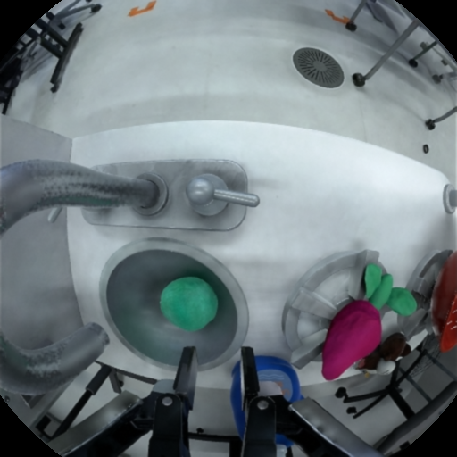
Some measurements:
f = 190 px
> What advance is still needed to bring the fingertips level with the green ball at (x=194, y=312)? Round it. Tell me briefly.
Roughly 0.07 m ahead of the tips.
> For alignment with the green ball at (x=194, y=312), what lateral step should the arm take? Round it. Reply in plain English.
0.03 m to the left to line up with the green ball at (x=194, y=312).
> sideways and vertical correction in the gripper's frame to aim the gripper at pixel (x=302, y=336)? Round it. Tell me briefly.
It's 0.08 m to the right and 0.04 m down.
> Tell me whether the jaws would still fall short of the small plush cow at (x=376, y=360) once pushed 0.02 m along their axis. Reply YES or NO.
YES
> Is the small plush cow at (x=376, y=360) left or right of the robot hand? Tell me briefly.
Right for the small plush cow at (x=376, y=360).
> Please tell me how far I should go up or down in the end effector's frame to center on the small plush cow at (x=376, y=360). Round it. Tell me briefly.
Moving 0.10 m down aligns it.
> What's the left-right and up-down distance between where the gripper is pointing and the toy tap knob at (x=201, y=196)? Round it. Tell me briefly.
0.01 m to the left and 0.10 m up.
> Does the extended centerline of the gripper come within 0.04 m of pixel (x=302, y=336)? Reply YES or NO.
NO
